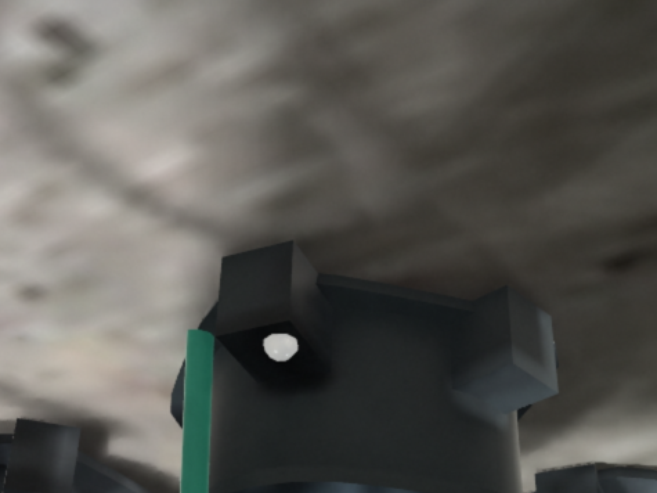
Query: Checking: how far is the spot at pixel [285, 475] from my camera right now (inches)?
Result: Somewhere near 4.1in.
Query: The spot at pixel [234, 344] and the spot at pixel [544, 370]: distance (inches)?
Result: Estimated: 1.1in.
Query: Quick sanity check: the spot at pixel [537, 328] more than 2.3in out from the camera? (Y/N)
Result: Y
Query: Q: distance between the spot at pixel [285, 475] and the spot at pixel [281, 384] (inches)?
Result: ~0.4in
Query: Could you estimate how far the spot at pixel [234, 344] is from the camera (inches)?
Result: It's 4.3in away.
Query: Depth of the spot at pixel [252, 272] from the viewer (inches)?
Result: It's roughly 4.3in from the lens.
